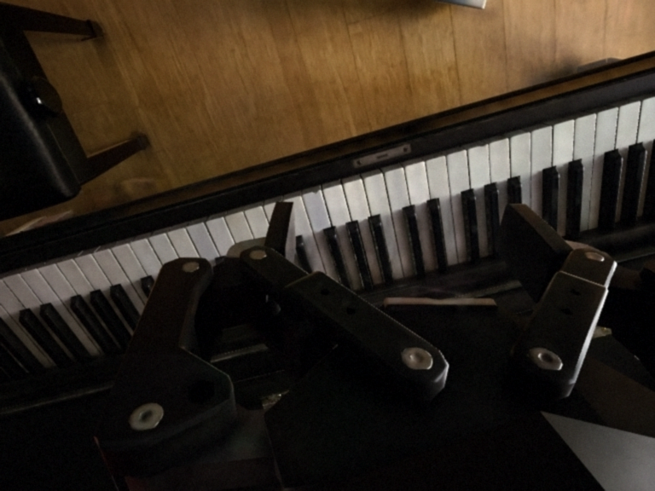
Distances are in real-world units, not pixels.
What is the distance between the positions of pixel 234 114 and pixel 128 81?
294 mm

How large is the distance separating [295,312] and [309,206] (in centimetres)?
35.6

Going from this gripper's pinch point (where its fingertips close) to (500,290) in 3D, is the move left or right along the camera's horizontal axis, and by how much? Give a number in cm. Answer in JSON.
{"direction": "right", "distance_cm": 16.4}

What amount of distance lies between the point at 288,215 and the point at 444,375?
0.085m

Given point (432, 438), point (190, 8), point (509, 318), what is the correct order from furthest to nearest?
point (190, 8), point (509, 318), point (432, 438)

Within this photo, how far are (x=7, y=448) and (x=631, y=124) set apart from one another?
2.651 ft

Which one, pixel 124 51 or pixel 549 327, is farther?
pixel 124 51

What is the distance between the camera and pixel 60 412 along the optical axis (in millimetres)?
461

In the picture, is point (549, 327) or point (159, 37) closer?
point (549, 327)

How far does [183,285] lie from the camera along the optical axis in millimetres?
100

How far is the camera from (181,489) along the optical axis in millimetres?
72

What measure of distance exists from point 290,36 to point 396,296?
85.3cm

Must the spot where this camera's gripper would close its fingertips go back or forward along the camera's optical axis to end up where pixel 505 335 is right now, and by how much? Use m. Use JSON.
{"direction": "back", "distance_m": 0.081}

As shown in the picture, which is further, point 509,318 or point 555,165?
point 555,165

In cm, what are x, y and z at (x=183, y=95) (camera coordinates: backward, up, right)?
(-107.9, 42.0, -40.3)

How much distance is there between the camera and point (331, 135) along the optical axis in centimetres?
114.8

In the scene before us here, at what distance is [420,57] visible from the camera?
3.507ft

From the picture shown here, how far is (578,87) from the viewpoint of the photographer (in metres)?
0.431

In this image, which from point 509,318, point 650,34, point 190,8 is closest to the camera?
point 509,318

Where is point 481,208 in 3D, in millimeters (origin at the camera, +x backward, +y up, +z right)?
(-459, 44, 184)

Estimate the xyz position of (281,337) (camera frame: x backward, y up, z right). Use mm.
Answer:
(-115, -28, -14)

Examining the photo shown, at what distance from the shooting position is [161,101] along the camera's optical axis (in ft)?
3.553

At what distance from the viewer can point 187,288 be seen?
0.324 feet

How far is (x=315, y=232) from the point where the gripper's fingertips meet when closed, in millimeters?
293

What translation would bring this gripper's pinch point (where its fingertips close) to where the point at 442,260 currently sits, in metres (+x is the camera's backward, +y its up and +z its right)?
(-0.308, -0.033, 0.114)

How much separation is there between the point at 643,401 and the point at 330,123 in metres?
1.127

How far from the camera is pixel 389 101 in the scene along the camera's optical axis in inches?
43.89
